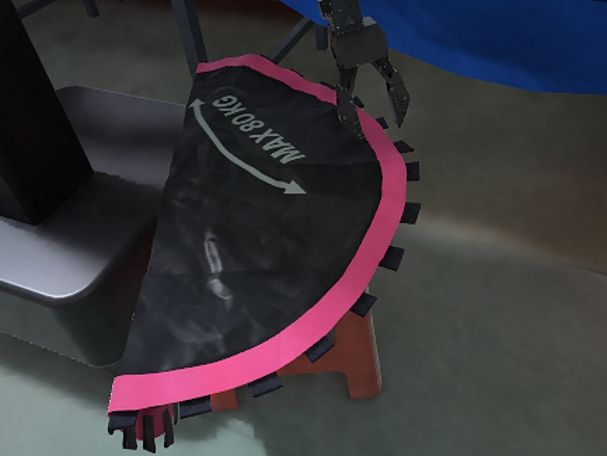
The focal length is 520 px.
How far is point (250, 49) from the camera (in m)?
2.238
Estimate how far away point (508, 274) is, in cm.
128.6
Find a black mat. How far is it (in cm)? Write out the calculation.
Position in the image: (230, 298)
Opposite edges: (153, 241), (375, 301)
Span in the image = √((375 - 153)² + (301 - 241)²) = 230 px
Physical span ≈ 32.5 cm
Distance from the camera = focal length · physical span / span in the image = 520 · 32.5 / 230 = 73.5 cm
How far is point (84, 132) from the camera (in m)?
1.279
